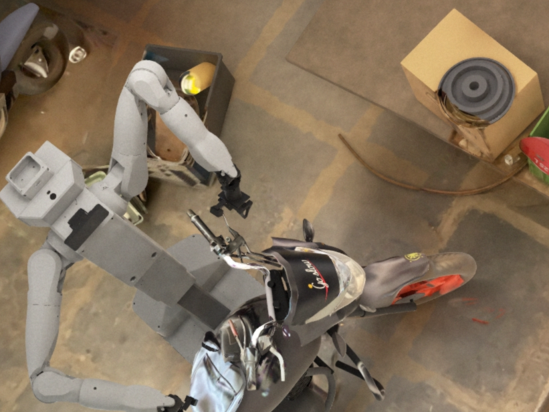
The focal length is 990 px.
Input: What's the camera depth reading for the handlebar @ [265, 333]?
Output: 3.62 meters
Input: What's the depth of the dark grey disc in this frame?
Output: 4.44 meters
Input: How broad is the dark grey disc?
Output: 0.35 meters
